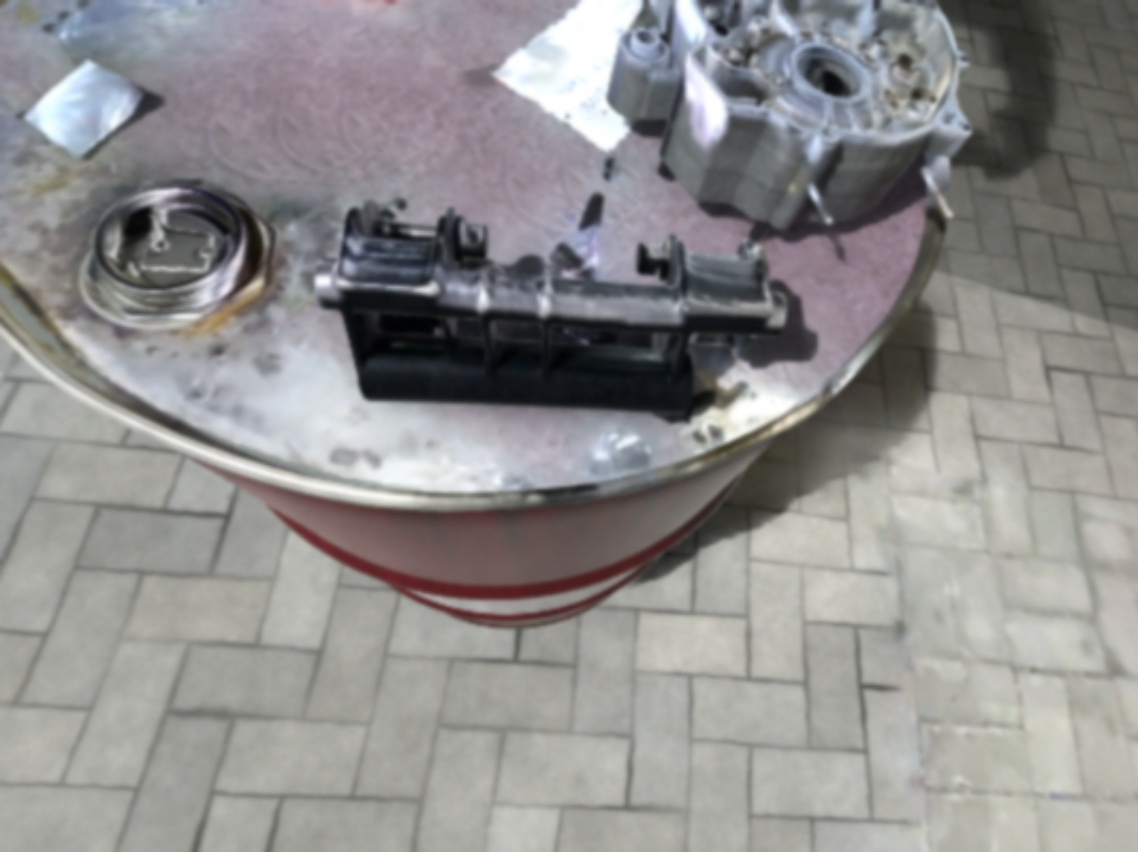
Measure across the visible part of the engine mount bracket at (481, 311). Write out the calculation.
Physical span ≈ 18.4 cm
Opposite edges: (314, 294), (755, 339)
Apparent span = sqrt((755 - 314)^2 + (339 - 294)^2) = 443 px
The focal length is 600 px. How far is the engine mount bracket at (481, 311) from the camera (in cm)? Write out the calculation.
Depth = focal length * physical span / apparent span = 600 * 18.4 / 443 = 24.9 cm
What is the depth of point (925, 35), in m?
0.371
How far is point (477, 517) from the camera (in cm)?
28.6
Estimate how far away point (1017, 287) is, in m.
1.556
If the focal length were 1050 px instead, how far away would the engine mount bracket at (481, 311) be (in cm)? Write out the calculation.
Depth = focal length * physical span / apparent span = 1050 * 18.4 / 443 = 43.6 cm
